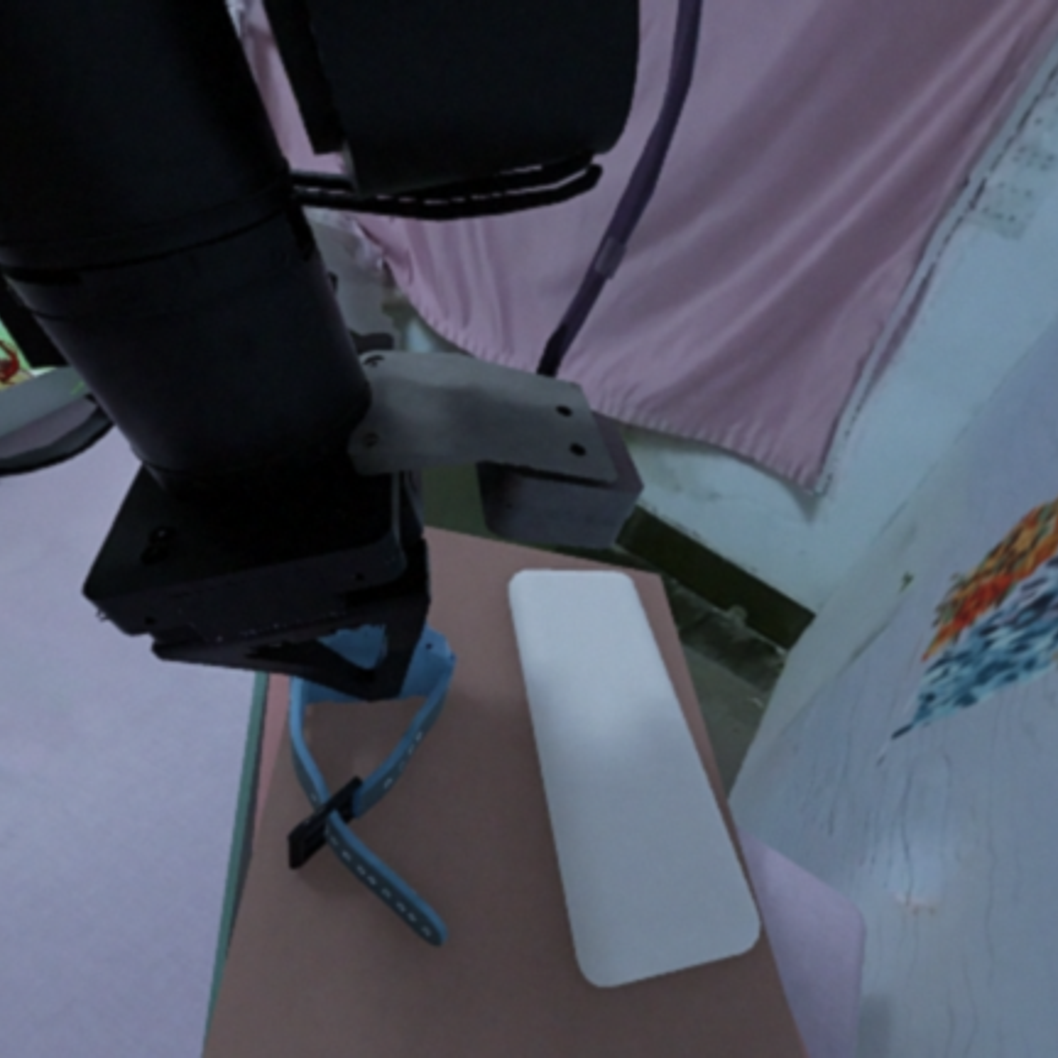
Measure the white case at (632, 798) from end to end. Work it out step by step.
Actual size ≈ 17.1 cm
Edge pixels: (576, 571), (675, 969)
Size in pixels = √((675 − 576)² + (969 − 571)²) = 410 px
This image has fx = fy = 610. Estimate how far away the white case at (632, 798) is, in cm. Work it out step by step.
Distance from the camera = focal length × actual size ÷ size in pixels = 610 × 17.1 ÷ 410 = 25.4 cm
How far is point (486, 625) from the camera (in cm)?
30.3
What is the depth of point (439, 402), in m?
0.165
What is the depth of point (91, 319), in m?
0.112
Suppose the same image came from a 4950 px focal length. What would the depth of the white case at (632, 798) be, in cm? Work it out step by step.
Distance from the camera = focal length × actual size ÷ size in pixels = 4950 × 17.1 ÷ 410 = 206.5 cm
